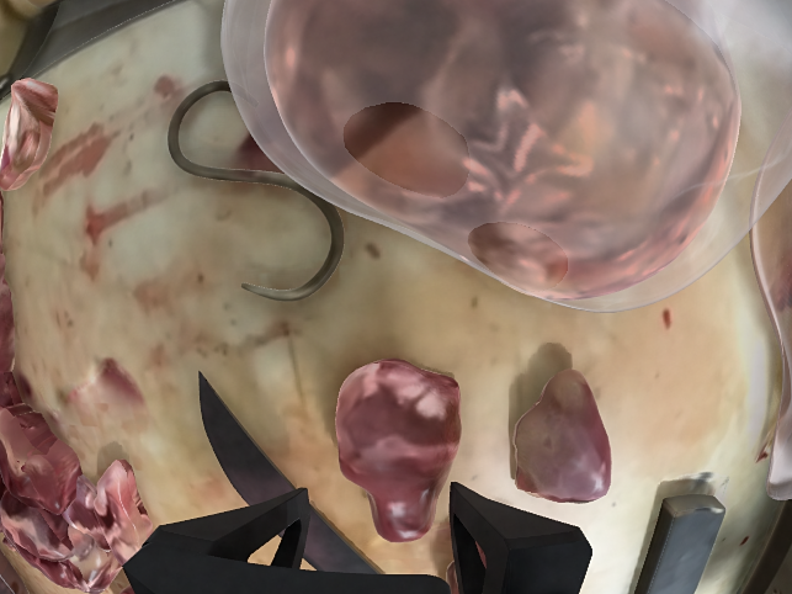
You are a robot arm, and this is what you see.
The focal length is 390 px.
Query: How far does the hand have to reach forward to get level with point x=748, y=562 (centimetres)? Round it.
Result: 2 cm.
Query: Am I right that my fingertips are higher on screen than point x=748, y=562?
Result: Yes.
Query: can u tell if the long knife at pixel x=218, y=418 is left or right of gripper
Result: Left.
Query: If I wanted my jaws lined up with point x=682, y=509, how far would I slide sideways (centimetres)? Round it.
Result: 16 cm to the right.
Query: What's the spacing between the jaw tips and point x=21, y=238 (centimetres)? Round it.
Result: 24 cm.
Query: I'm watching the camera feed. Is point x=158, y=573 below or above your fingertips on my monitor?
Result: Below.
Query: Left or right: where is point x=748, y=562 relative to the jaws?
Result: Right.
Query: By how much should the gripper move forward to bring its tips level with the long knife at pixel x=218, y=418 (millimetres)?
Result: 15 mm.
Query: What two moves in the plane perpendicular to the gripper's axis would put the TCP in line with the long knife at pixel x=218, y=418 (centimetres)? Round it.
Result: 7 cm to the left, 3 cm up.
